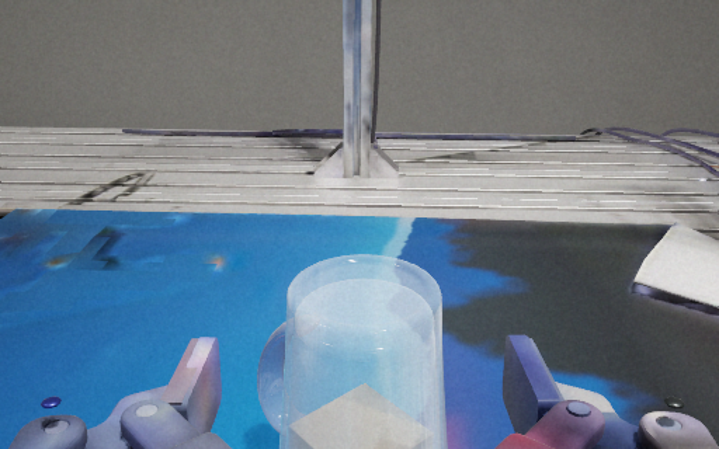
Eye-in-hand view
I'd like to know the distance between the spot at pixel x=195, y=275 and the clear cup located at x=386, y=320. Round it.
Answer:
Best guess: 33 centimetres.
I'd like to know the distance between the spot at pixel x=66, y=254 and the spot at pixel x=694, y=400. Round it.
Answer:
Best guess: 51 centimetres.
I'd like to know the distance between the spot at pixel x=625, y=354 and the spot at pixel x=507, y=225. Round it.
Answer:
Best guess: 22 centimetres.
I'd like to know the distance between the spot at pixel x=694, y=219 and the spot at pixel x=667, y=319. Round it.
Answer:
Best guess: 21 centimetres.
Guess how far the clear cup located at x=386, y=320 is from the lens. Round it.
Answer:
Somewhere near 28 centimetres.
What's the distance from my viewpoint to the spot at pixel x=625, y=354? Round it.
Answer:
The spot at pixel x=625, y=354 sits about 47 centimetres away.
